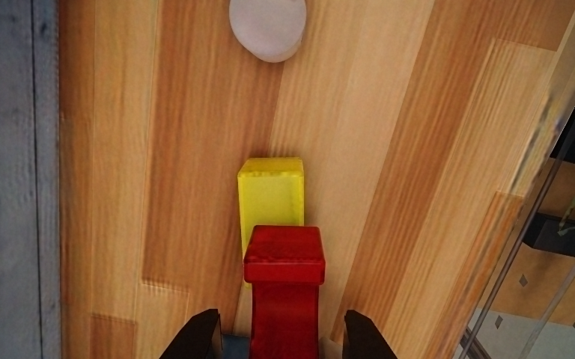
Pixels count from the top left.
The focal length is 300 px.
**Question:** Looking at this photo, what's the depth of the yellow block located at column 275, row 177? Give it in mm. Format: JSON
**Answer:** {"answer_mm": 129}

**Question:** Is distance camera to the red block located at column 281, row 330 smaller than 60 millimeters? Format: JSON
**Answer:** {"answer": false}

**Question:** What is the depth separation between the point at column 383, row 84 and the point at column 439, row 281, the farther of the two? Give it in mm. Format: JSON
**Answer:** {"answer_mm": 30}

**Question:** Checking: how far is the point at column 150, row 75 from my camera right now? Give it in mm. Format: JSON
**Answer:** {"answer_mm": 146}

